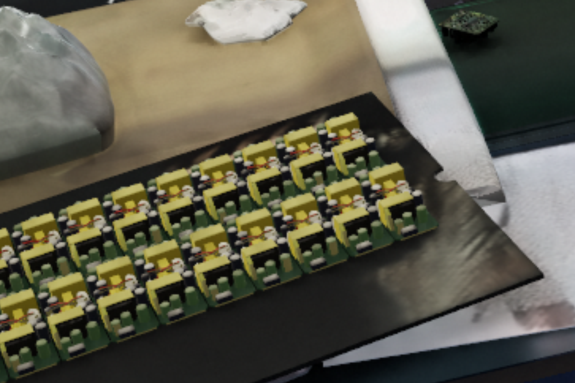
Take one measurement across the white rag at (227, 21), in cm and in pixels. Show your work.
True size ~ 10.5 cm
Edges: (185, 20), (292, 23)
Size in the image = sqrt((292 - 185)**2 + (23 - 20)**2) = 107 px
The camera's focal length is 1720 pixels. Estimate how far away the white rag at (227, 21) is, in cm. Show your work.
Depth = focal length * true size / size in the image = 1720 * 10.5 / 107 = 168.8 cm
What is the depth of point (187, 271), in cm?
124.8
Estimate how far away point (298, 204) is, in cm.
130.3
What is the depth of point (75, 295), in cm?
125.5
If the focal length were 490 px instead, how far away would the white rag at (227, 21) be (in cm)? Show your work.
Depth = focal length * true size / size in the image = 490 * 10.5 / 107 = 48.1 cm
